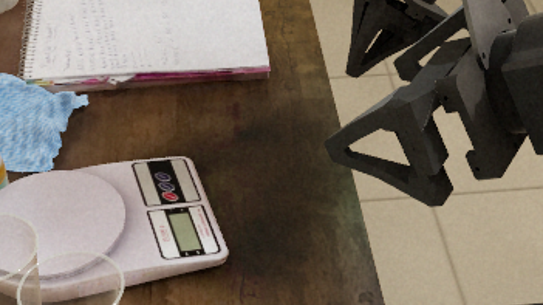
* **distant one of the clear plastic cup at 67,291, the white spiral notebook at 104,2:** white spiral notebook
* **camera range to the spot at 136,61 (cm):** 117.5
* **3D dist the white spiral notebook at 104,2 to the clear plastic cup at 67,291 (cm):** 53.6
